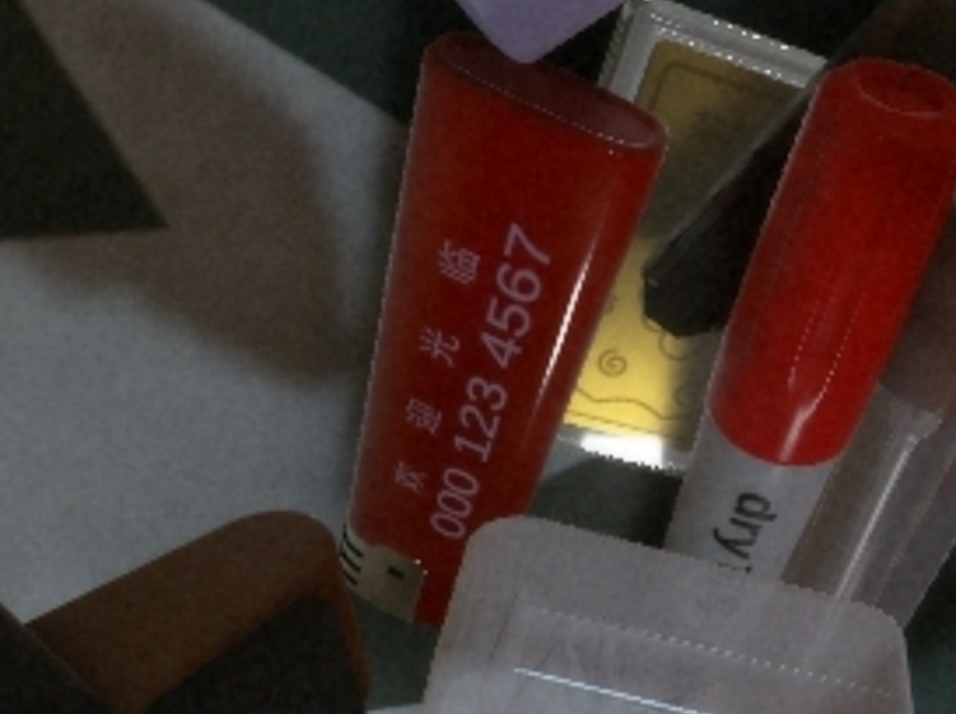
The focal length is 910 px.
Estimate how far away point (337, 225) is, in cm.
10.5
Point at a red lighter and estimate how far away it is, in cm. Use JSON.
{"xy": [527, 201], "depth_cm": 8.3}
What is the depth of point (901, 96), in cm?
7.7
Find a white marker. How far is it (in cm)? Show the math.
Location: (716, 498)
Edge pixels: (683, 478), (805, 527)
Span in pixels = sqrt((805 - 683)**2 + (527 - 478)**2) = 131 px
Physical span ~ 1.6 cm
Depth = focal length * physical span / span in pixels = 910 * 1.6 / 131 = 11.1 cm
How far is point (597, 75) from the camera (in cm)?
9.5
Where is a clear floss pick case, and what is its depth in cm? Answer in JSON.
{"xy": [733, 701], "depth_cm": 9.7}
